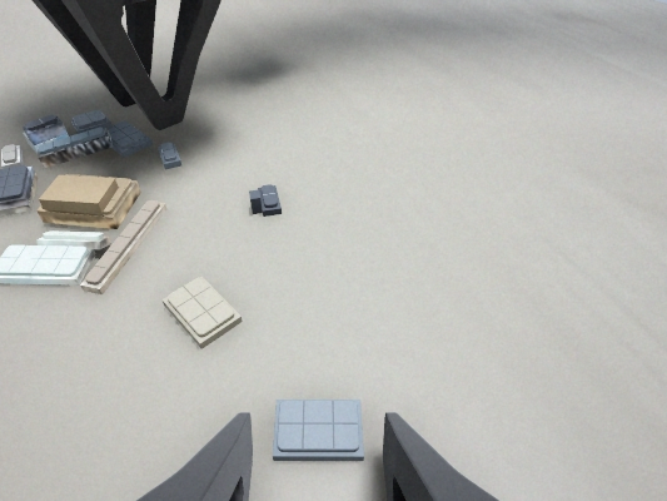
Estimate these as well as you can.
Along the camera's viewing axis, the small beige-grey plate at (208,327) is 14.6cm out.
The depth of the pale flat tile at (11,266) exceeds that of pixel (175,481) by 8.6cm.
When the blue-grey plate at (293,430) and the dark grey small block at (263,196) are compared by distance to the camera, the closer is the blue-grey plate.
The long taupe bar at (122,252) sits 16.9cm from the camera.
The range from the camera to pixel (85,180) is 18.4cm.
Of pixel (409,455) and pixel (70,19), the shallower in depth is pixel (409,455).
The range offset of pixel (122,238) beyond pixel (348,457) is 5.2cm.
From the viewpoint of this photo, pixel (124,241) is 17.2cm away.
